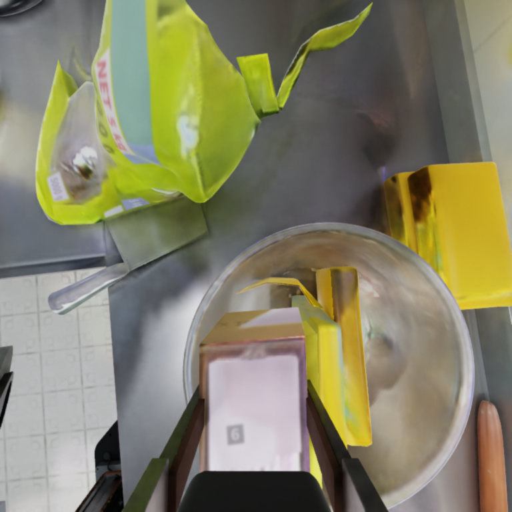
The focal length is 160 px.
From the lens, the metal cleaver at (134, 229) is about 27.1 cm away.
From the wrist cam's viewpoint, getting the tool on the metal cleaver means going up.
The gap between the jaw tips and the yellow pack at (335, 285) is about 12.9 cm.
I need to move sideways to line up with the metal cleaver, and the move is 20.2 cm to the left.
